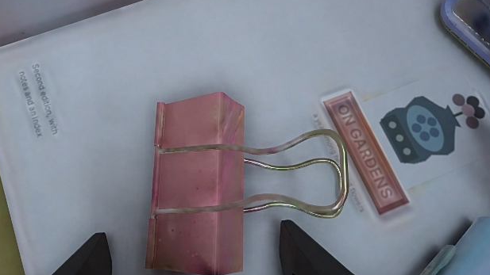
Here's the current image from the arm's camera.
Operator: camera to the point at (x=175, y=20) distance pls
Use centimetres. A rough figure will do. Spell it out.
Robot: fourteen centimetres
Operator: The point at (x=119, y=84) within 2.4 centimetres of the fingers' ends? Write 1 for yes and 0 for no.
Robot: 0
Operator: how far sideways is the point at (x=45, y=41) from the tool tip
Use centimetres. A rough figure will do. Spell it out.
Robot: five centimetres left
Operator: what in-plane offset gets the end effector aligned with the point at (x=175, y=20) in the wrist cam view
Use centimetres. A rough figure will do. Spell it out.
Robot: zero centimetres left, five centimetres up
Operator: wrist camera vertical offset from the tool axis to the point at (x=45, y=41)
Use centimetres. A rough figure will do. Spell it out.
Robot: five centimetres up
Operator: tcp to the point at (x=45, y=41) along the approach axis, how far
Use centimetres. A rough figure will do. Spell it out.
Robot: five centimetres
